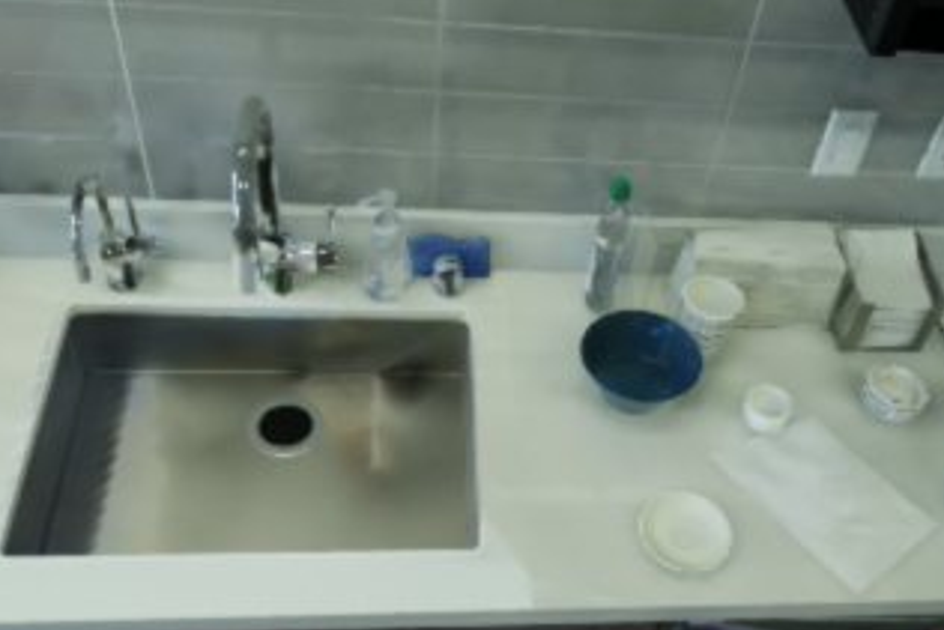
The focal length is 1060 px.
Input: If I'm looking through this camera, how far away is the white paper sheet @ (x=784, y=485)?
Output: It's about 1.45 m away.
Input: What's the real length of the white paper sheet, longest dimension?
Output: Roughly 0.25 m.
